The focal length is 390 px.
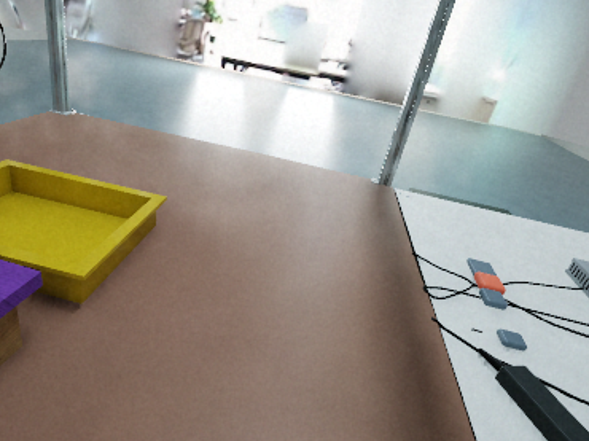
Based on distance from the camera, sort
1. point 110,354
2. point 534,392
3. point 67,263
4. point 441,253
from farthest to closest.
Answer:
point 441,253, point 534,392, point 67,263, point 110,354

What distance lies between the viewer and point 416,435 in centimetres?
47.8

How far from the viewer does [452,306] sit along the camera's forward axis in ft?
2.505

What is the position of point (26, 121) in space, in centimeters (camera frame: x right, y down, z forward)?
(-84.4, -30.9, 115.6)

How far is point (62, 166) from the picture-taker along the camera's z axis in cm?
92.8

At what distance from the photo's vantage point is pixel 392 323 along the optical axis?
66.0 cm

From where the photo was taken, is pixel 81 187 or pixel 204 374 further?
pixel 81 187

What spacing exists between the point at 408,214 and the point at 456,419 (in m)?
0.686

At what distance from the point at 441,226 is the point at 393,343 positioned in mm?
567

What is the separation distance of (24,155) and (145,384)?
31.37 inches

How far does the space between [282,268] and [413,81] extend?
0.734 m

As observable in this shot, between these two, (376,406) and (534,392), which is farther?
(534,392)

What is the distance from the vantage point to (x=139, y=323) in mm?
530

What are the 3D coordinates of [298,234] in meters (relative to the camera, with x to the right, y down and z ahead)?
(0.004, 0.033, 0.870)

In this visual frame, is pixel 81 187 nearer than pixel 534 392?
No

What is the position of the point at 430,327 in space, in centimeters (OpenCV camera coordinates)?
(22.4, 18.0, 67.6)

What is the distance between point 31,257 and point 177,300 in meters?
0.213

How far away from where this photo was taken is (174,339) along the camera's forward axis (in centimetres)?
52.0

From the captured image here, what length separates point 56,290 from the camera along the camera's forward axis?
1.742 ft

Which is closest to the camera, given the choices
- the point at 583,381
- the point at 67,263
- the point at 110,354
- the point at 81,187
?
the point at 110,354

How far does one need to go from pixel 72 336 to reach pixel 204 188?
21.91 inches

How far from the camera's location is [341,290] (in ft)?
2.342

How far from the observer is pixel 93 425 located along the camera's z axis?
0.390 metres
